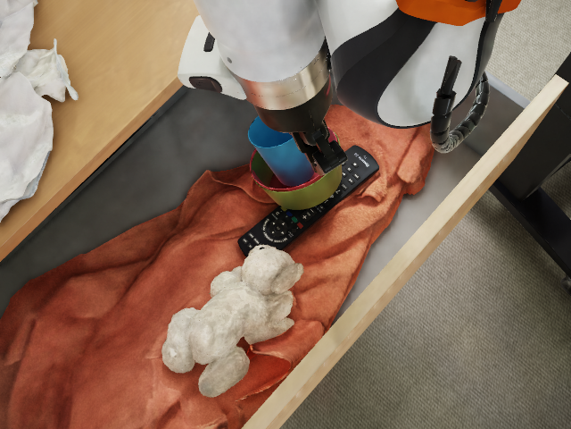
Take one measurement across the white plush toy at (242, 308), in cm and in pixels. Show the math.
Physical size ≈ 18.0 cm
Edge pixels: (183, 372), (291, 257)
Size in pixels = √((291 - 183)² + (372 - 257)²) = 158 px
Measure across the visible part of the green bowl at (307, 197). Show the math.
Physical size ≈ 9.1 cm
Edge pixels: (269, 195), (339, 184)
Size in pixels = √((339 - 269)² + (195 - 184)²) = 71 px
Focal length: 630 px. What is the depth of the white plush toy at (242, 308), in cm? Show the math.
Depth = focal length × physical size / size in pixels = 630 × 18.0 / 158 = 71.8 cm
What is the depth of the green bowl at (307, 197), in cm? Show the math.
Depth = focal length × physical size / size in pixels = 630 × 9.1 / 71 = 80.7 cm
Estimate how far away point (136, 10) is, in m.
0.705
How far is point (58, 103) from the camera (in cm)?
67.2
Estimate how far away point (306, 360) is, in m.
0.614
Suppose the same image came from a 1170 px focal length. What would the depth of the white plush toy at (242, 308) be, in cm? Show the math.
Depth = focal length × physical size / size in pixels = 1170 × 18.0 / 158 = 133.3 cm
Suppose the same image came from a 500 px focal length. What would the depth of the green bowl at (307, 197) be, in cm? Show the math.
Depth = focal length × physical size / size in pixels = 500 × 9.1 / 71 = 64.1 cm
